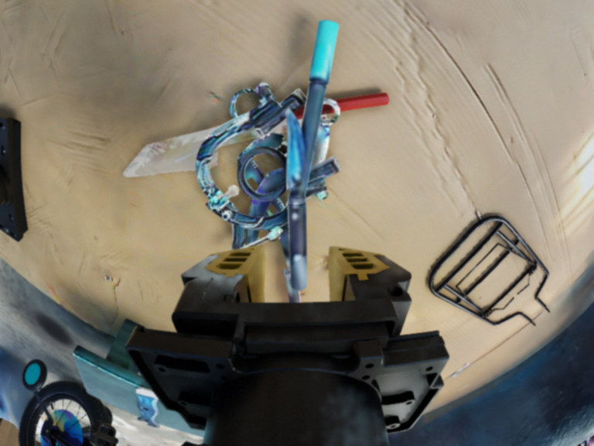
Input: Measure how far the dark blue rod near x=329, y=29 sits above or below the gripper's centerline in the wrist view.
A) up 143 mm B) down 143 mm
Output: A
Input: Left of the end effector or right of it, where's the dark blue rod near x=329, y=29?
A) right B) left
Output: A
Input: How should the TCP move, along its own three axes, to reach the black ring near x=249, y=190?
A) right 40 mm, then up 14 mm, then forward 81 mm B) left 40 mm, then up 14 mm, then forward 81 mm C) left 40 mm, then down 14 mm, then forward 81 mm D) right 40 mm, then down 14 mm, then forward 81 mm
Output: B
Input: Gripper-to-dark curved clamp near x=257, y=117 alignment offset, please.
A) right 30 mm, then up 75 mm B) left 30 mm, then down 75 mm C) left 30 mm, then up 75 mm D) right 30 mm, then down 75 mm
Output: C
